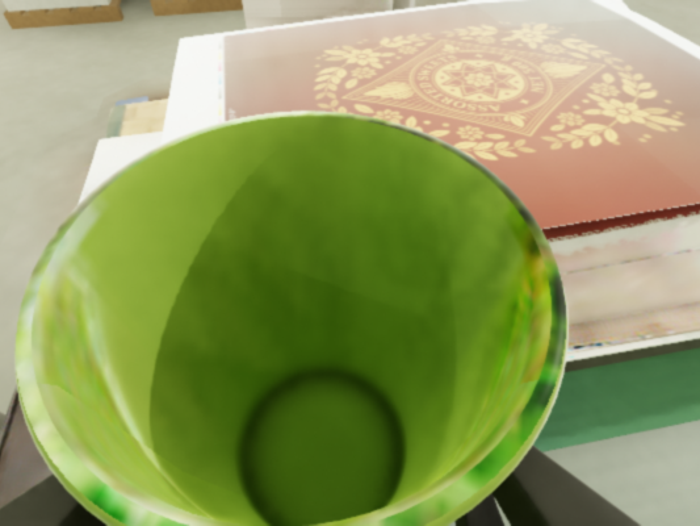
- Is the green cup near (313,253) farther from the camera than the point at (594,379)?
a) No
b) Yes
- a
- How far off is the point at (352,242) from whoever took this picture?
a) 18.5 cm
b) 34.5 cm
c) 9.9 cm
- c
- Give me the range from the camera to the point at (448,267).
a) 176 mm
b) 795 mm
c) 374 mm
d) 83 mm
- d
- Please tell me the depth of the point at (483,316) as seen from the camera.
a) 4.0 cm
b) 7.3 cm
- b
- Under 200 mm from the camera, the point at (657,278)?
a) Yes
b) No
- b
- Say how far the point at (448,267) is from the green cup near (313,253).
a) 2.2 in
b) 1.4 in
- b
